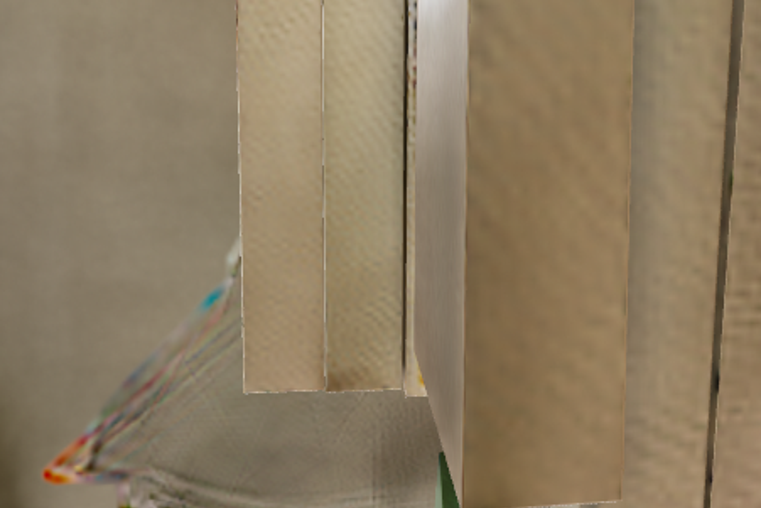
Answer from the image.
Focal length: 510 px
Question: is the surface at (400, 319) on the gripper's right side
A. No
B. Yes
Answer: A. No

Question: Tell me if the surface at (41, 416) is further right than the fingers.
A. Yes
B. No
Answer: B. No

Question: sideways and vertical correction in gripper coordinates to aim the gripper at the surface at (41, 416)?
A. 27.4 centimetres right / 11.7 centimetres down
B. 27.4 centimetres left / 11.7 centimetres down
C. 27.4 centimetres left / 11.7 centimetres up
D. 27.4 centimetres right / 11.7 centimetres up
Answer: B. 27.4 centimetres left / 11.7 centimetres down

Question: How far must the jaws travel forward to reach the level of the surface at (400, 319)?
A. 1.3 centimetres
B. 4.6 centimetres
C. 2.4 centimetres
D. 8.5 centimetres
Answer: D. 8.5 centimetres

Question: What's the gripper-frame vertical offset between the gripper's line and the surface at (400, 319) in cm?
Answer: 0.7 centimetres up.

